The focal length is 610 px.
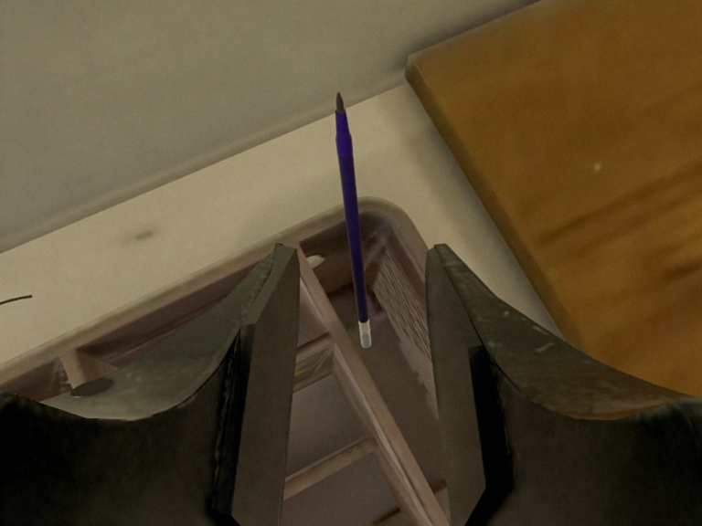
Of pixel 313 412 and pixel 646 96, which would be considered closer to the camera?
pixel 313 412

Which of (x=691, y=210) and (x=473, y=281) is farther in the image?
(x=691, y=210)

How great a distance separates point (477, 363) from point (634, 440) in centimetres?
4.8

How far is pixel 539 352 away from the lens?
8.5 cm

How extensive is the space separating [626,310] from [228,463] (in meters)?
0.207

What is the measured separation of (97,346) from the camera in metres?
0.175

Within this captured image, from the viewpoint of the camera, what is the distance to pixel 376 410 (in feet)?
0.543

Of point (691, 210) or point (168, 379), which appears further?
point (691, 210)

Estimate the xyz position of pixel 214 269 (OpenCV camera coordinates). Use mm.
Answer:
(-39, 2, 175)

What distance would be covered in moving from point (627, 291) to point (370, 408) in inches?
5.47

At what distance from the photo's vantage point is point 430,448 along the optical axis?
0.790 feet

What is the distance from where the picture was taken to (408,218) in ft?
0.600

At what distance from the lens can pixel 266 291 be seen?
0.112 meters

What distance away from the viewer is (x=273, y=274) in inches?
4.83

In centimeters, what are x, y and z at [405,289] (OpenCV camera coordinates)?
(1.8, 0.9, 20.6)

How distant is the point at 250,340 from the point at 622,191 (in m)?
0.218

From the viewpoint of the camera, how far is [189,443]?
7.1cm
